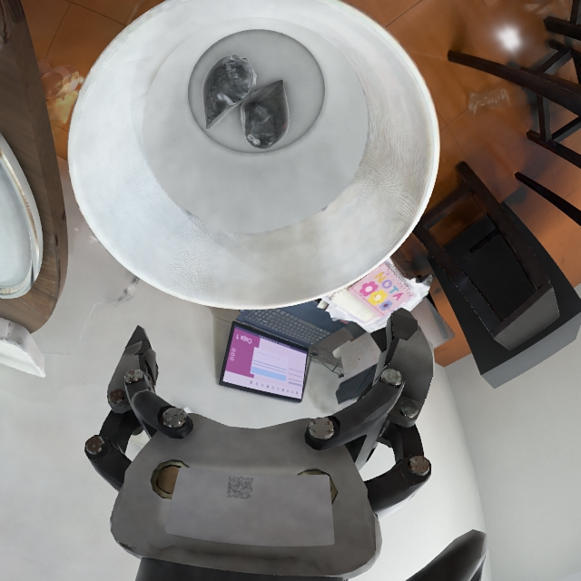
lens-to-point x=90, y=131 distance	16.5 cm
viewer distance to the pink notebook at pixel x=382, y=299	85.8 cm
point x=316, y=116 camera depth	48.8 cm
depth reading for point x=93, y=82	12.1 cm
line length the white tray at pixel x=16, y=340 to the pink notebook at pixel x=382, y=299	92.0 cm
